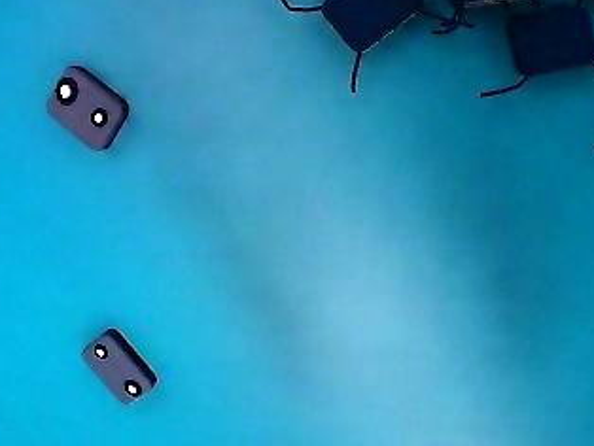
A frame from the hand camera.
### Of the spot at pixel (324, 82) and the spot at pixel (207, 418), is the latter farther from the camera? (yes/no)
yes

### How far back from the lens is the spot at pixel (362, 324)? Give it in centimetres.
11.4

### Depth estimate for the spot at pixel (400, 140), please. Give it in centimetres.
10.3

### please estimate depth for the spot at pixel (568, 282)
Give it in centimetres.
10.5

### Range to the spot at pixel (521, 403)? Give it in centimetres.
11.4

